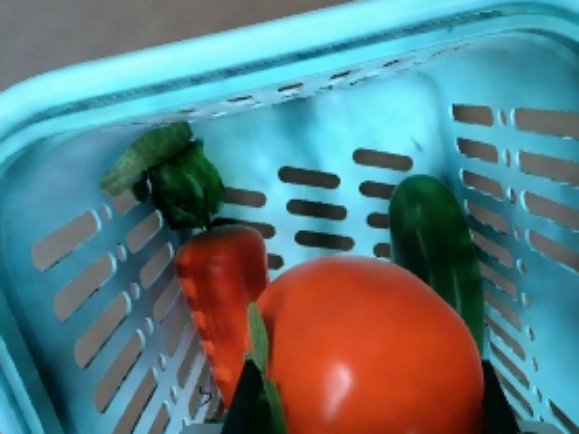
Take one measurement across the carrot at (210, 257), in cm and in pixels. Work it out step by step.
Real span ≈ 4.5 cm
Edges: (176, 277), (257, 231)
Span in the image = √((257 − 176)² + (277 − 231)²) = 93 px
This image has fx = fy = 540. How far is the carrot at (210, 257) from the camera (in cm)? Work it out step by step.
Distance = focal length × real span ÷ span in the image = 540 × 4.5 ÷ 93 = 26.1 cm
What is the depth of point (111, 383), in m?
0.307
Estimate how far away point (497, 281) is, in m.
0.321
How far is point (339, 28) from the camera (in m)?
0.125
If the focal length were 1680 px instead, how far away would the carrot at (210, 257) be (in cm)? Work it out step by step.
Distance = focal length × real span ÷ span in the image = 1680 × 4.5 ÷ 93 = 81.3 cm
